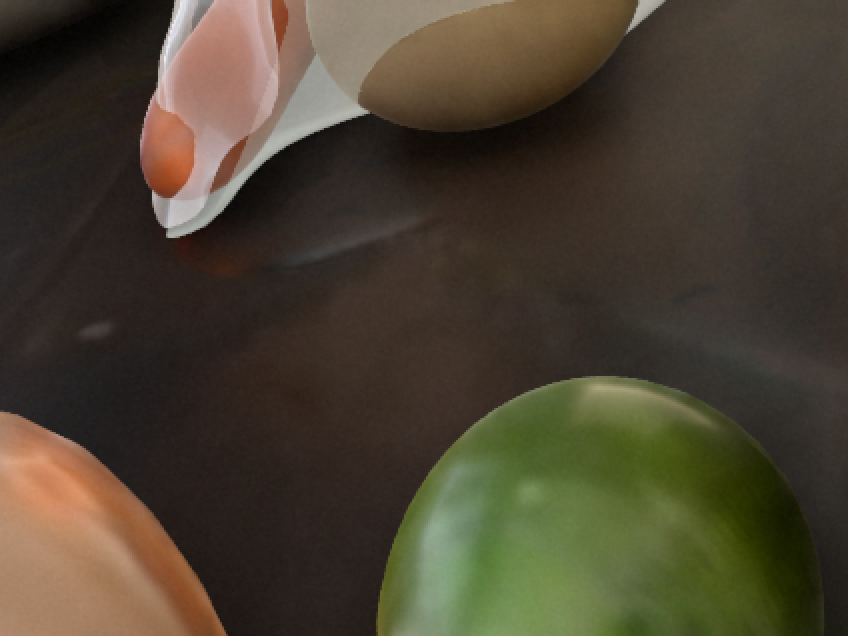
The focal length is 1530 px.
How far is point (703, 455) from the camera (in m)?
0.15
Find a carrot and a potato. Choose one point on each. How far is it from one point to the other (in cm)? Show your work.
Carrot: pixel (169, 141), depth: about 26.7 cm
Potato: pixel (517, 45), depth: about 26.7 cm
Difference in the image plane: about 6.3 cm
Depth difference = 26.7 - 26.7 = 0.0 cm
Total distance = sqrt(difference in the image plane^2 + depth difference^2) = sqrt(6.3^2 + 0.0^2) = 6.3 cm
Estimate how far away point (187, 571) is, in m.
0.16
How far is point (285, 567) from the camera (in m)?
0.20
